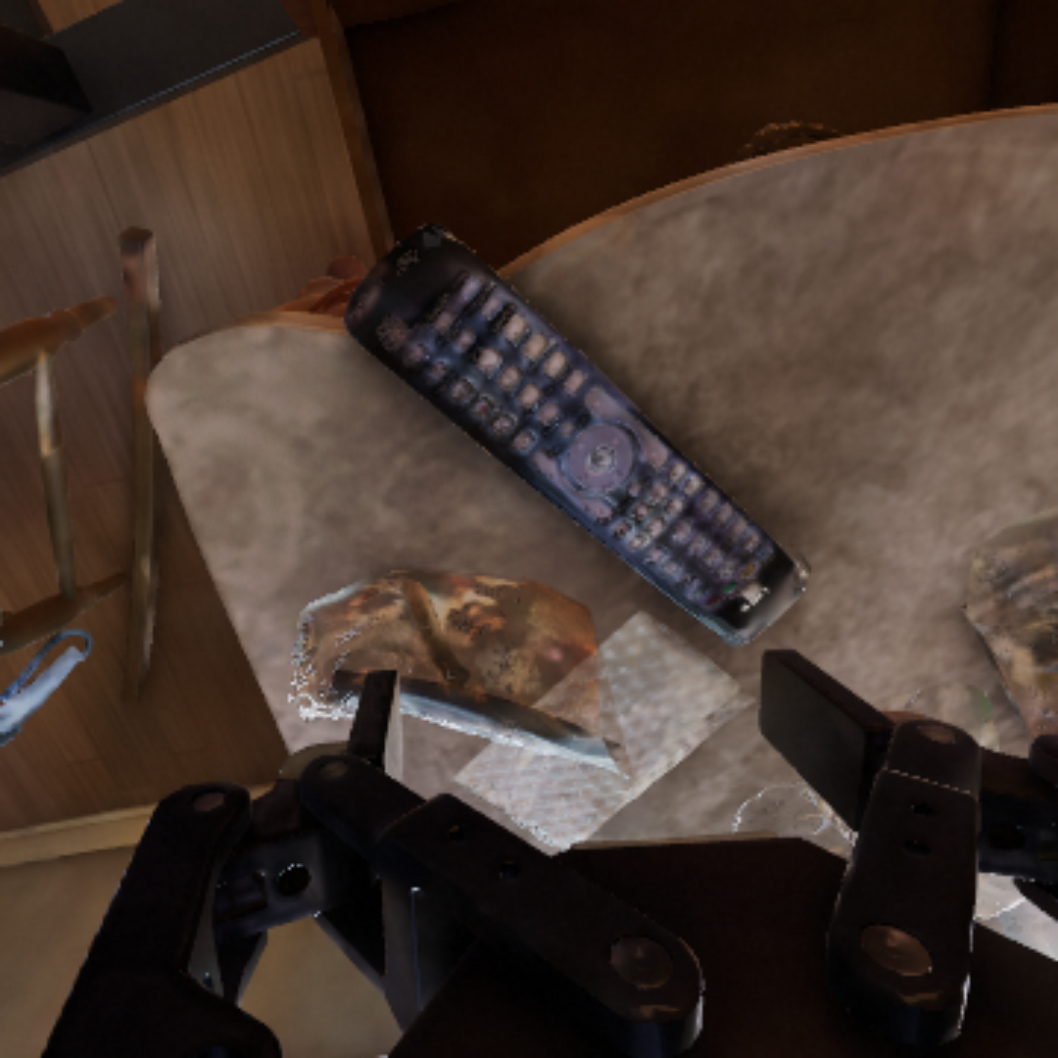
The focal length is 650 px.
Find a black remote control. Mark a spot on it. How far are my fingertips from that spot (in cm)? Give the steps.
Where the fingertips would meet: pixel (571, 676), depth ~ 16.8 cm
Black remote control: pixel (727, 556), depth ~ 25.6 cm
Ahead = object depth - fingertip depth = 25.6 - 16.8 = 8.8 cm
Right of the fingertips ~ 7.7 cm
Down from the fingertips ~ -2.7 cm
Total distance = sqrt(ahead**2 + right**2 + down**2) = sqrt(8.8**2 + 7.7**2 + (-2.7)**2) = 12.0 cm
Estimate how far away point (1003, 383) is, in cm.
25.9
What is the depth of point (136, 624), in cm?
89.5
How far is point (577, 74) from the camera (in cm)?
40.0
